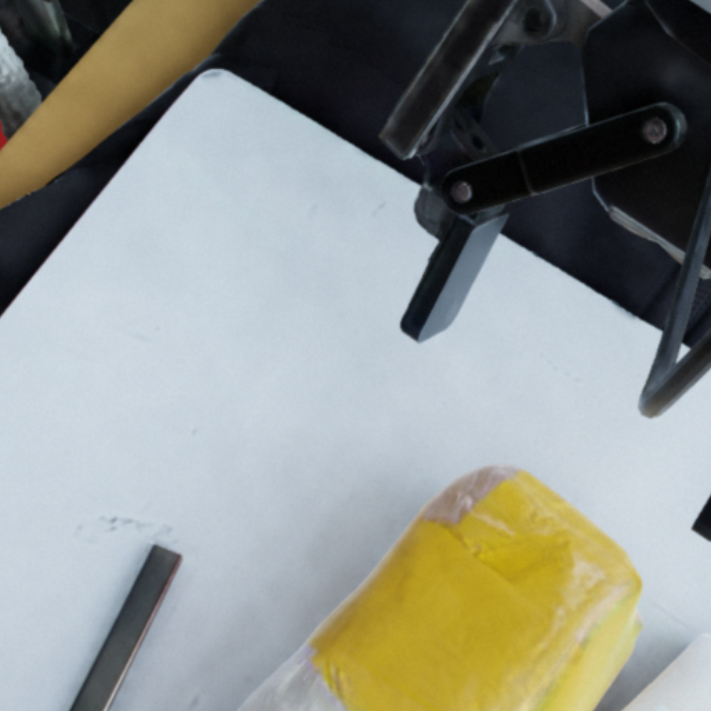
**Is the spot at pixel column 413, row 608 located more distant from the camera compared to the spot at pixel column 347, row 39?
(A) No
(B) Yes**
A

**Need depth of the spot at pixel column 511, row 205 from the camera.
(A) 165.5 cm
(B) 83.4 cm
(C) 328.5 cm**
B

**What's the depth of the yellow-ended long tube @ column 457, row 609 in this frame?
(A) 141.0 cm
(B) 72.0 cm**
B

